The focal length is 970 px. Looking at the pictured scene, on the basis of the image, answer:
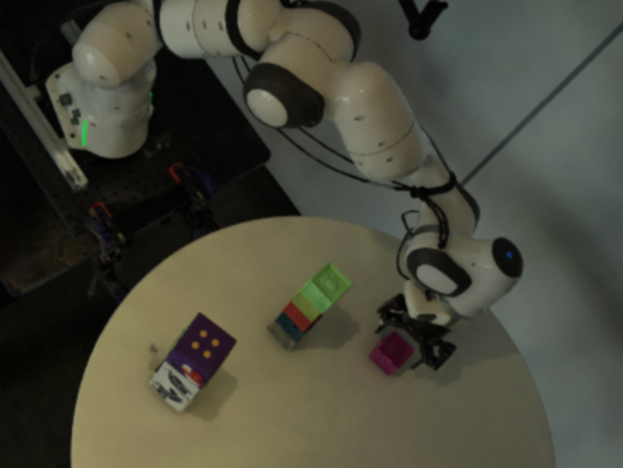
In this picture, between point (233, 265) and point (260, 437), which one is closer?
point (260, 437)

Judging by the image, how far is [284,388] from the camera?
69.60 inches

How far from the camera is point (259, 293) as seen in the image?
182.6cm

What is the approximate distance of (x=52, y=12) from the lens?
195.8 centimetres

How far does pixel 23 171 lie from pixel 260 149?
18.98 inches

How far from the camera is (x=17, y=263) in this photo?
1746mm

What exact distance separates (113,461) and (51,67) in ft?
2.610

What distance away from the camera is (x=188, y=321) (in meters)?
1.761

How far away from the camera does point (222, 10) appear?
1381 millimetres

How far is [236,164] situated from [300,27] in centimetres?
60.7

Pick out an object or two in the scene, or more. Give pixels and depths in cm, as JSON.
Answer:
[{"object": "green cube", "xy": [328, 290], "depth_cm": 157.4}, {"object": "multicoloured cube", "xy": [199, 366], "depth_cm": 148.6}, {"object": "patterned plush cube", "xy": [164, 373], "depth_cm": 159.5}, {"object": "magenta cube", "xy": [399, 347], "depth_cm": 181.4}]

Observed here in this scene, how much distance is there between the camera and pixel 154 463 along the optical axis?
164.4 cm

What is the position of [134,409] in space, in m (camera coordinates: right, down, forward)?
(-0.308, 0.306, 1.669)

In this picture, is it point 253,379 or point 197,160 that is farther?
point 197,160

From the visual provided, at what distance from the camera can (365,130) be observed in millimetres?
1386

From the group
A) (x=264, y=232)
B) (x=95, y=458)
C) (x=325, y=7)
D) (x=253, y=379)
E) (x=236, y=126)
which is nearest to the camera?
(x=325, y=7)

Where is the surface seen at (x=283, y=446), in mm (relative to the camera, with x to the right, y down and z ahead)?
(-51, 380, 1725)

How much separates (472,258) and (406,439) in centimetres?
43.5
